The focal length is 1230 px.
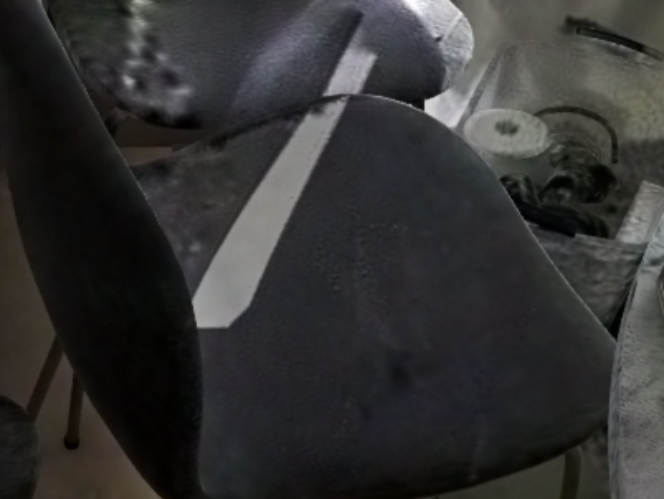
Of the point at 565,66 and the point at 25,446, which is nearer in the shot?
the point at 25,446

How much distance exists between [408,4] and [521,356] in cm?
51.9

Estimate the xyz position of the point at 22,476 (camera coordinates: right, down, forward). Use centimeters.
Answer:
(-21.2, 15.5, 84.0)

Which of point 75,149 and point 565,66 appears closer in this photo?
point 75,149

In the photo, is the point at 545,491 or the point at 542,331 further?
the point at 545,491

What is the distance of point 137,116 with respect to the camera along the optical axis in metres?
1.193

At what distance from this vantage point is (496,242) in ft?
3.712

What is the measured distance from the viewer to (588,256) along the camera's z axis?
1557 millimetres

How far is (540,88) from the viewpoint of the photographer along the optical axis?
6.251 ft

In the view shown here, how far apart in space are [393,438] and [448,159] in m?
0.352

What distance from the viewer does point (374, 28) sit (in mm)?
1335

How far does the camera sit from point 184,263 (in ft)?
3.494

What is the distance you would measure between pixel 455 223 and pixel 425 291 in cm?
9.4

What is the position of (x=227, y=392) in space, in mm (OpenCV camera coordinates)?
(-83, 113, 970)

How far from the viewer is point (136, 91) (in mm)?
1190

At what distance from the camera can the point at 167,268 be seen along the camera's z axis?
0.668m

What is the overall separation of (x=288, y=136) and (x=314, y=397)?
29.6 cm

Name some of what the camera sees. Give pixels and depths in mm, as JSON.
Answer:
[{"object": "chair", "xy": [266, 351], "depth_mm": 1014}]
